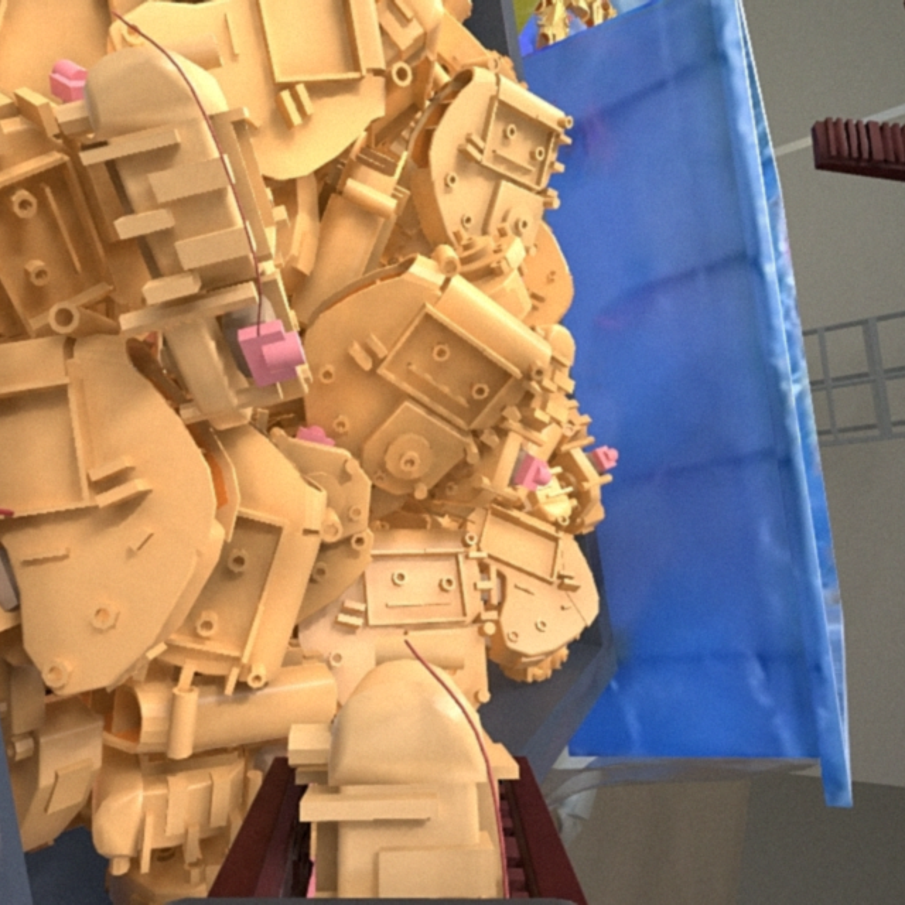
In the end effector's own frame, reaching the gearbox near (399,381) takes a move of 0.2 centimeters to the left, 7.6 centimeters up and 11.5 centimeters forward.
